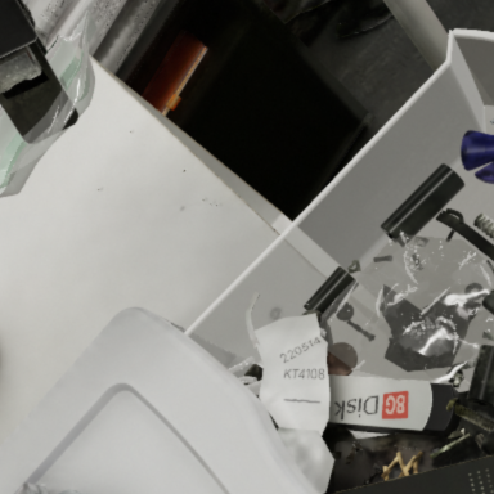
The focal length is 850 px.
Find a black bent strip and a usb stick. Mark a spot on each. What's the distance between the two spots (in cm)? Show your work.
Black bent strip: pixel (486, 245), depth ~ 28.8 cm
Usb stick: pixel (365, 412), depth ~ 28.1 cm
Difference across the image ~ 7.0 cm
Depth difference = 28.8 - 28.1 = 0.7 cm
Straight-line distance = sqrt(difference across the image**2 + depth difference**2) = sqrt(7.0**2 + 0.7**2) = 7.0 cm
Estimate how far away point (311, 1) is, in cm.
160.5
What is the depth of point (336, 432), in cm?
29.2
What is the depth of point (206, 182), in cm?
52.9
